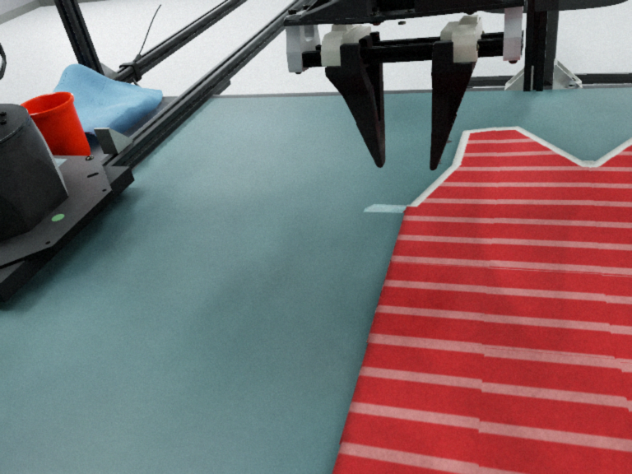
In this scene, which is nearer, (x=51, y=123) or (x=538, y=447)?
(x=538, y=447)

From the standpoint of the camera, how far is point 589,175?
0.475 meters

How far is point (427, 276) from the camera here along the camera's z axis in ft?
1.326

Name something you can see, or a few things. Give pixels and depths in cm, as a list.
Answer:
- bracket [115,145]: 61.4 cm

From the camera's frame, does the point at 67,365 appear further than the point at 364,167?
No

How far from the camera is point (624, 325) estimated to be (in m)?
0.342

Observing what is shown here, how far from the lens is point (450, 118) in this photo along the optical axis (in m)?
0.388

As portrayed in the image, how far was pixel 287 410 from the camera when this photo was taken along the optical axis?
1.103 feet

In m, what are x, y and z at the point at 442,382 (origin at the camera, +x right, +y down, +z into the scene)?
(0.070, 0.081, 0.329)

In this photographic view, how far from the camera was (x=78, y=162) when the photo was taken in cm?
59.1

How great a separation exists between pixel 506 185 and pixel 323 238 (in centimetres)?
15.5

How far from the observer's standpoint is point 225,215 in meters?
0.523

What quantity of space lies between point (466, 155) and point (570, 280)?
18.6cm

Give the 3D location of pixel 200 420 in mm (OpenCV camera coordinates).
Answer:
(-66, 106, 340)

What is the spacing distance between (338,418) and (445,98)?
0.687 ft

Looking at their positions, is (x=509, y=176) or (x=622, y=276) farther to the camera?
(x=509, y=176)

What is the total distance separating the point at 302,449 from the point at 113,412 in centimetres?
12.2

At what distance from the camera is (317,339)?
1.243ft
